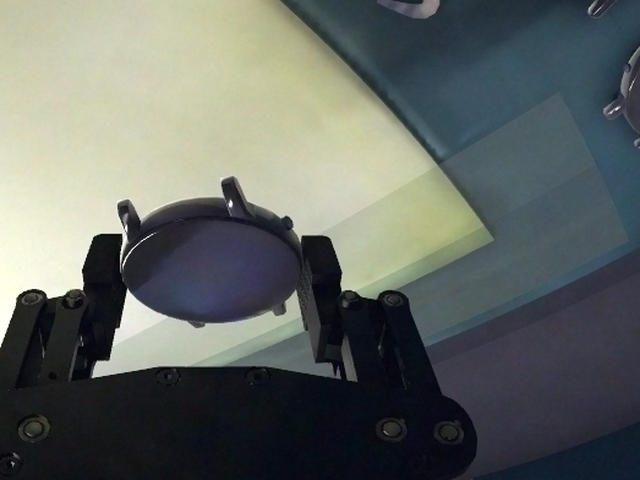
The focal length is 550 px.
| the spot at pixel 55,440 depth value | 3.0 inches |
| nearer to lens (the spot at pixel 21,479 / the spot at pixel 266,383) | The spot at pixel 21,479 |
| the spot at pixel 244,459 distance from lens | 3.1 inches |
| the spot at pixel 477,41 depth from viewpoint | 6.8 inches |
